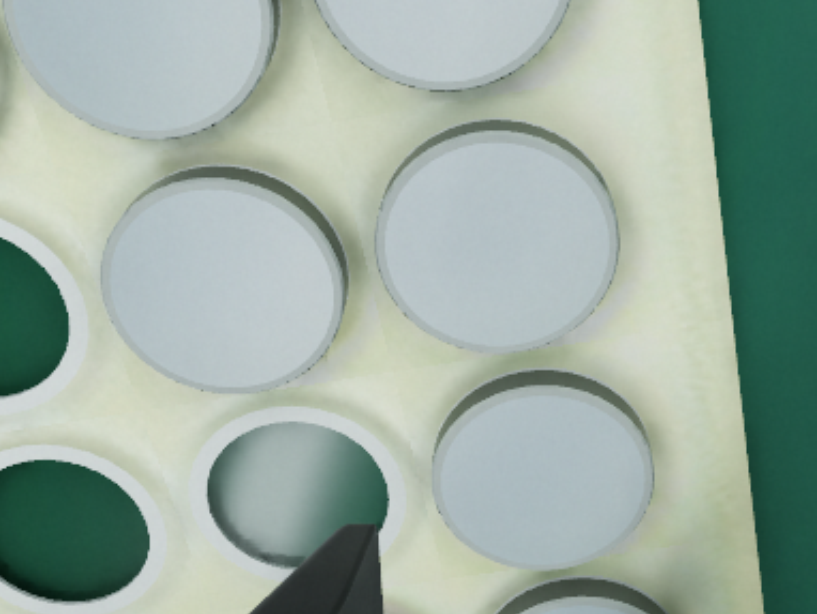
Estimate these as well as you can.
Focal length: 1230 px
the grey disc located at x=542, y=439 measured width - 2.7 centimetres
depth to the grey disc located at x=542, y=439 - 14.5 centimetres
